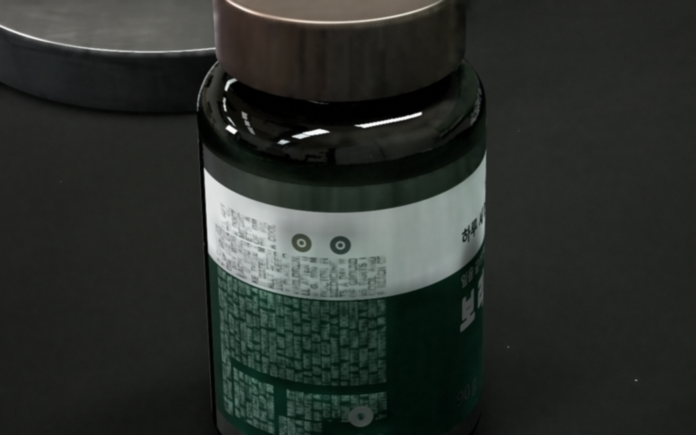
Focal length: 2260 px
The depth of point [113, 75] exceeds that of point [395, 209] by 20.6 centimeters.
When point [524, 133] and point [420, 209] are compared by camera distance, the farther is point [524, 133].
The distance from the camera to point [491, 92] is 69.7 centimeters.
